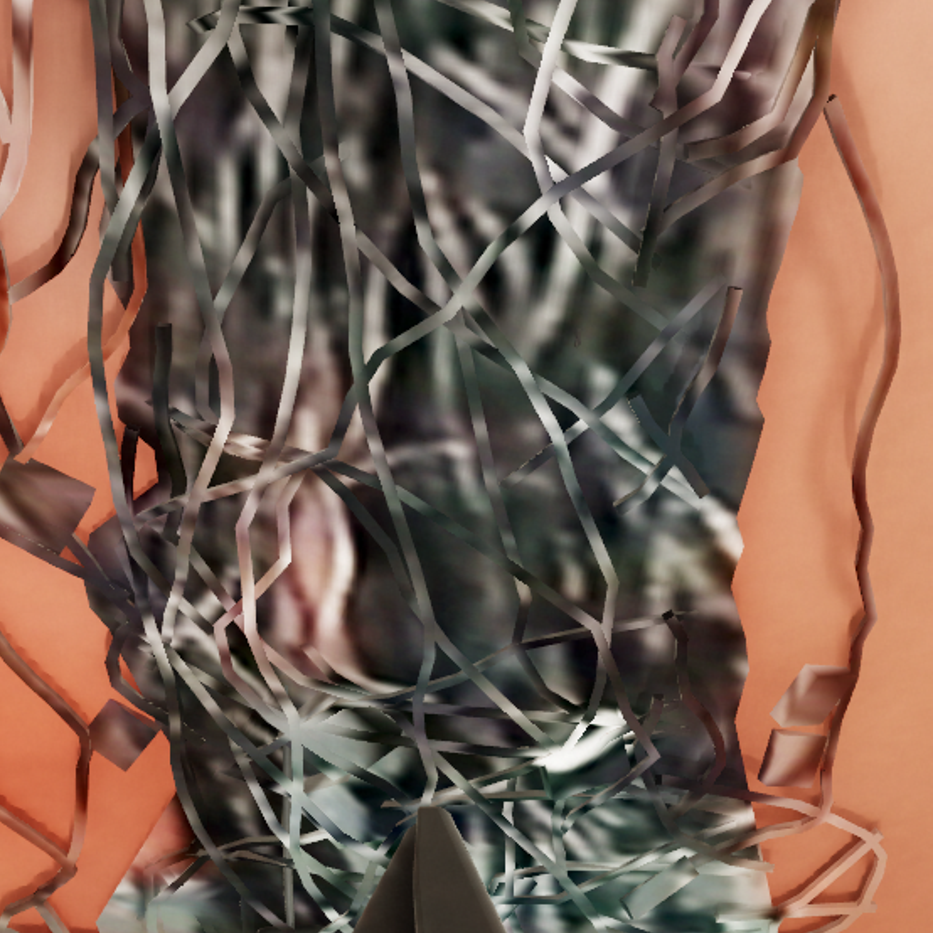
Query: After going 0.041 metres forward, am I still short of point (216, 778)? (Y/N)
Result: N
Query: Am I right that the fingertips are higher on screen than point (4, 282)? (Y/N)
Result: N.
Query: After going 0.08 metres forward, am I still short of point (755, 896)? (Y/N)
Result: N
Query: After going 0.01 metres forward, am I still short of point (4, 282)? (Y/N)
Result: Y
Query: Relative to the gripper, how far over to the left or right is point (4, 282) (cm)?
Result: Approximately 4 centimetres to the left.
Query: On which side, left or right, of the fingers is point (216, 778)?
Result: That's left.
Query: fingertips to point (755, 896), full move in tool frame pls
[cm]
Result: Move the gripper 5 centimetres to the right, 4 centimetres down and 4 centimetres forward.
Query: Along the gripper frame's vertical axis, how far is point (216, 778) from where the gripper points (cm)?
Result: In the gripper's own frame, the vertical correction needed to align with point (216, 778) is 1 centimetre down.
